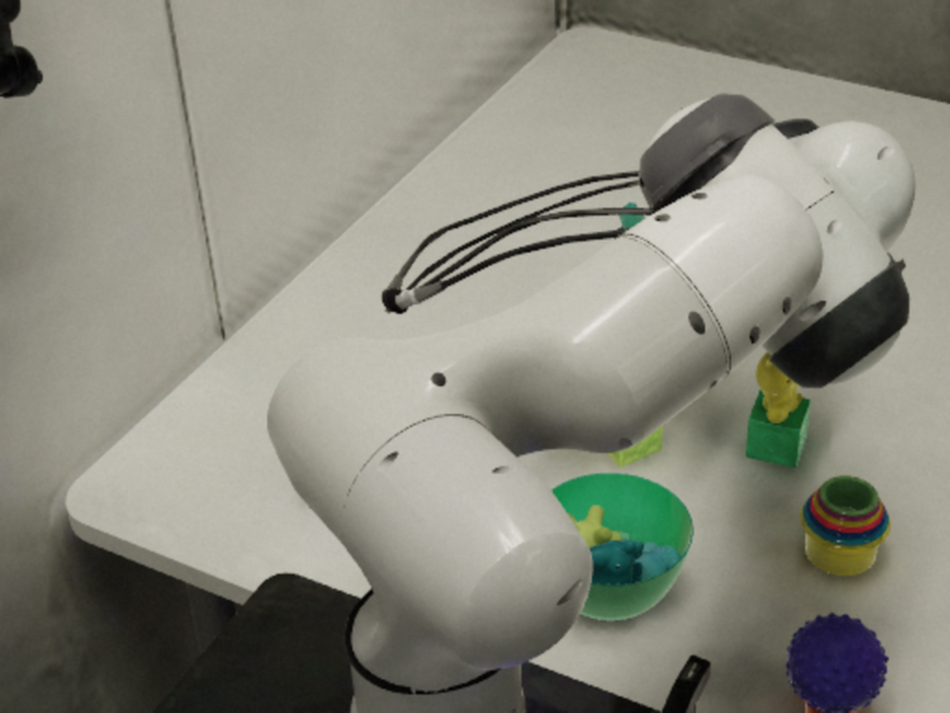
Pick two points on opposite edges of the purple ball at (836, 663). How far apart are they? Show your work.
Real size ≈ 8.2 cm
Endpoints: (786, 659), (886, 668)
Apparent size = √((886 - 786)² + (668 - 659)²) = 100 px
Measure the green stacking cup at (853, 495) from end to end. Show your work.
Real size ≈ 5.5 cm
Endpoints: (820, 495), (877, 495)
Apparent size = 877 - 820 = 57 px
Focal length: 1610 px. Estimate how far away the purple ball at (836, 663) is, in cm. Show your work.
Depth = focal length × real size / apparent size = 1610 × 8.2 / 100 = 132.0 cm
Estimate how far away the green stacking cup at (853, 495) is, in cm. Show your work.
Depth = focal length × real size / apparent size = 1610 × 5.5 / 57 = 155.4 cm
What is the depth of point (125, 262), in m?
1.67
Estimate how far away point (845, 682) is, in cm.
132.9
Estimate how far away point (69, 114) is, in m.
1.53
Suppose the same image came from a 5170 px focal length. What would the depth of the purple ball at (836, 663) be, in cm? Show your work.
Depth = focal length × real size / apparent size = 5170 × 8.2 / 100 = 423.9 cm
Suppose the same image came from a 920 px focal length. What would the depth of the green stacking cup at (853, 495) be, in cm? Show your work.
Depth = focal length × real size / apparent size = 920 × 5.5 / 57 = 88.8 cm
